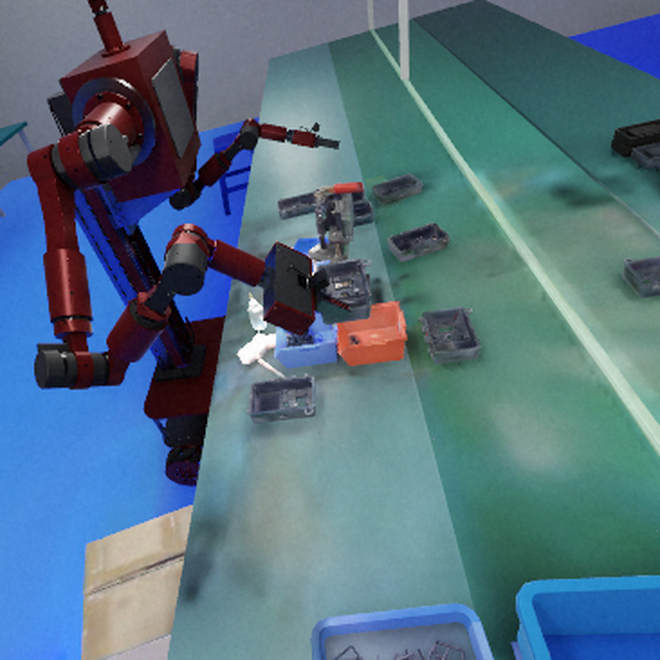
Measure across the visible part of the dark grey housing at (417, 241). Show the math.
Actual size ≈ 15.2 cm
Edge pixels: (390, 250), (446, 232)
Apparent size = √((446 − 390)² + (250 − 232)²) = 59 px
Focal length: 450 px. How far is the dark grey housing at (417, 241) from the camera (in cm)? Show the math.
Depth = focal length × actual size ÷ apparent size = 450 × 15.2 ÷ 59 = 115.9 cm
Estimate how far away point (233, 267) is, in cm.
70.3
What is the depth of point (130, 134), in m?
0.941
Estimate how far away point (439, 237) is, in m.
1.225
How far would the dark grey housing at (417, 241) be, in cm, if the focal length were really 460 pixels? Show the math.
Depth = focal length × actual size ÷ apparent size = 460 × 15.2 ÷ 59 = 118.5 cm
